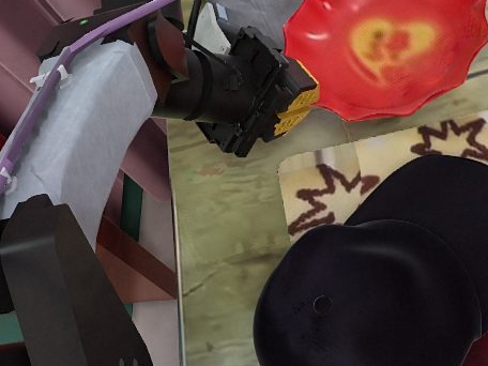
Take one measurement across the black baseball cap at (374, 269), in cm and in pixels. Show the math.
True span ≈ 16.4 cm
Edges: (319, 225), (470, 347)
Span in the image = √((470 - 319)² + (347 - 225)²) = 194 px
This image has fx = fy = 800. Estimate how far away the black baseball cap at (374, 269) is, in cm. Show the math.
Depth = focal length · true span / span in the image = 800 · 16.4 / 194 = 67.6 cm
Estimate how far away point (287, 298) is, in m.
0.678
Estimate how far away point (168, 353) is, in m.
1.331
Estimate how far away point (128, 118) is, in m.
0.478
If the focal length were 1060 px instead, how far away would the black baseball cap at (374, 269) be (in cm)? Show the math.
Depth = focal length · true span / span in the image = 1060 · 16.4 / 194 = 89.6 cm
